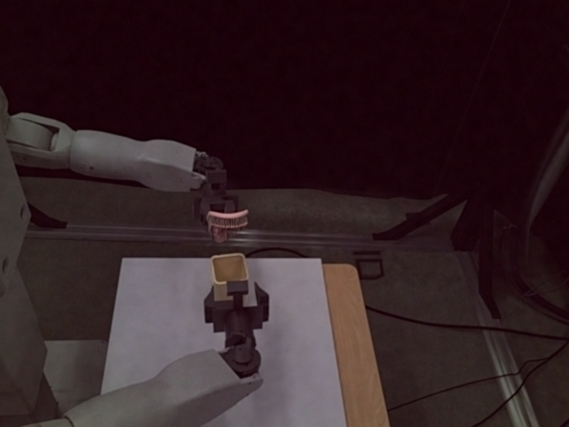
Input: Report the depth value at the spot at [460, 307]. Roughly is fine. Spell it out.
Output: Seven feet.
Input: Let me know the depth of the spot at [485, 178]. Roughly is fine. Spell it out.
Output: Seven feet.
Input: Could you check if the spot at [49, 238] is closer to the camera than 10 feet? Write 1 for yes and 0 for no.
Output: 1
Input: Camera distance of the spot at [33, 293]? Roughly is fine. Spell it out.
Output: Seven feet.
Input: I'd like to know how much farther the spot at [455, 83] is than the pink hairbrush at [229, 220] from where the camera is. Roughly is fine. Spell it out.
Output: Four feet.
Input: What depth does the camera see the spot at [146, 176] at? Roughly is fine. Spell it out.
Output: Four feet.
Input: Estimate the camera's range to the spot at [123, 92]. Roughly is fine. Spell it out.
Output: Seven feet.
